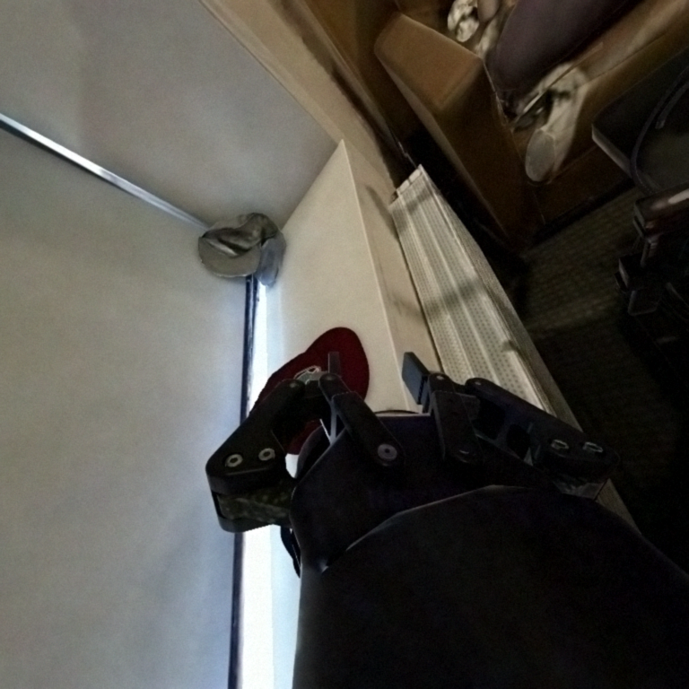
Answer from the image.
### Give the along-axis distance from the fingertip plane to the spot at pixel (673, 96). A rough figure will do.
about 4in

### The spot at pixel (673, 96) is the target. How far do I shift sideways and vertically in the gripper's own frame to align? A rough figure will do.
right: 11in; up: 8in

